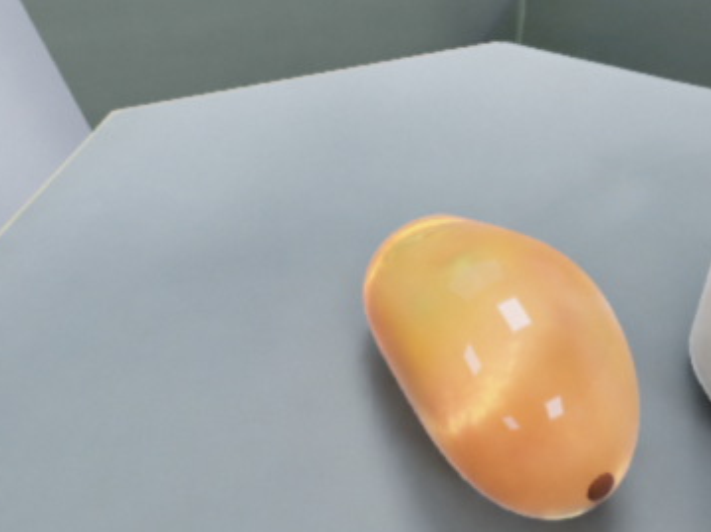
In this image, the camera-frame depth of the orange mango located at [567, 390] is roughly 3.2 inches.
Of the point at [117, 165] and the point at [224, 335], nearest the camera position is the point at [224, 335].
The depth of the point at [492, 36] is 56.9 inches.
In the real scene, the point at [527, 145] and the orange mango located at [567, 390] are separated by 10.2 inches, point to point.
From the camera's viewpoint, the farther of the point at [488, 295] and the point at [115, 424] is the point at [115, 424].
